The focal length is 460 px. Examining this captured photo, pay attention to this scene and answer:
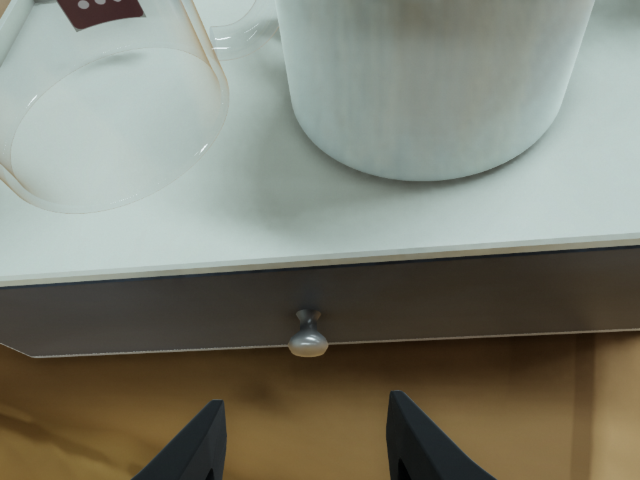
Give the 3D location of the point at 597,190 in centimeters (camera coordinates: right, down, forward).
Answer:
(6.8, -1.2, 11.3)

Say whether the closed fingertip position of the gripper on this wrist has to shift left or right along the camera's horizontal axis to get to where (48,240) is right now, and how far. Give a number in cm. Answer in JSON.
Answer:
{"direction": "left", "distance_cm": 7.3}

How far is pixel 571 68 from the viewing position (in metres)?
0.11

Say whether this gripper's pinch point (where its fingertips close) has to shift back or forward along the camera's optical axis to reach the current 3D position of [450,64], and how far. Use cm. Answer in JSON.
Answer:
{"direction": "back", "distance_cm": 2.1}

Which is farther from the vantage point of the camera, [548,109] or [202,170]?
[202,170]

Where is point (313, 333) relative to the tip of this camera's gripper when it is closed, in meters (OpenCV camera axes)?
(0.001, -0.015, 0.024)

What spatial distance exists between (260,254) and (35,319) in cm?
8.5

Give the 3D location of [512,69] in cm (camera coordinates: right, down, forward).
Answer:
(3.9, -3.5, 9.3)

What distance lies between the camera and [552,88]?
106 millimetres

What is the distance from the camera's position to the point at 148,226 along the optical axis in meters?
0.13

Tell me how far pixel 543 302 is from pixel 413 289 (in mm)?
41

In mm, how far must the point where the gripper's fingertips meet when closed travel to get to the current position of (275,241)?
43

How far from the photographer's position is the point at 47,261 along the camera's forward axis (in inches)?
4.89

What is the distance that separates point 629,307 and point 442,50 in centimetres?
10.5

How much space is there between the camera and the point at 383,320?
0.15 metres

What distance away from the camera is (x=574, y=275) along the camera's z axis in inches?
4.77

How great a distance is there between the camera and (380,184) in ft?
0.40

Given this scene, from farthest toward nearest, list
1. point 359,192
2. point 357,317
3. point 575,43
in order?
point 357,317 → point 359,192 → point 575,43

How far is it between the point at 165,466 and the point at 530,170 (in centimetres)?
10.6

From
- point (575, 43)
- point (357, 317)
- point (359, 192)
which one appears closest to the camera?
point (575, 43)

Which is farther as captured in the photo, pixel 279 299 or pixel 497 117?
pixel 279 299

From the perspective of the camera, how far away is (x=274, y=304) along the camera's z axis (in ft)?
0.45

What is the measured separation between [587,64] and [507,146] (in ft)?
0.16

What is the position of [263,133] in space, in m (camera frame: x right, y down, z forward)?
(-0.017, -0.032, 0.138)

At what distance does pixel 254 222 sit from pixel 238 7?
0.10 m

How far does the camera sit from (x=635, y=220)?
0.351 feet
